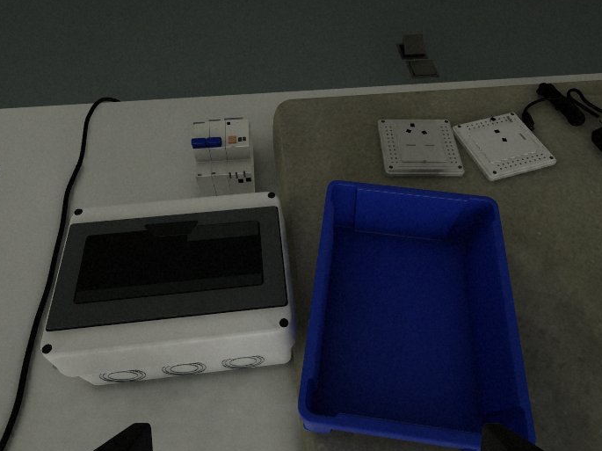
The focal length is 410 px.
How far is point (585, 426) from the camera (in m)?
0.312
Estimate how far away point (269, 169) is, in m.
0.536
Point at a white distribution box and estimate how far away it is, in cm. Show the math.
Position in the image: (180, 280)
Endpoints: (51, 300), (290, 274)
Apparent span = √((290 − 51)² + (300 − 274)²) = 240 px
Physical span ≈ 19.0 cm
Distance from the camera = focal length × physical span ÷ apparent span = 410 × 19.0 ÷ 240 = 32.5 cm
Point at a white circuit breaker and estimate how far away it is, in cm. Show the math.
Position in the image: (217, 171)
Endpoints: (196, 159), (253, 154)
Apparent span = √((253 − 196)² + (159 − 154)²) = 57 px
Physical span ≈ 6.5 cm
Distance from the camera = focal length × physical span ÷ apparent span = 410 × 6.5 ÷ 57 = 46.8 cm
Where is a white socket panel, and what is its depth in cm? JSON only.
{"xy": [492, 153], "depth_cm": 46.0}
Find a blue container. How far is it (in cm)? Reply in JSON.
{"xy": [408, 301], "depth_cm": 35.9}
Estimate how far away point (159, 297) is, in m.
0.329
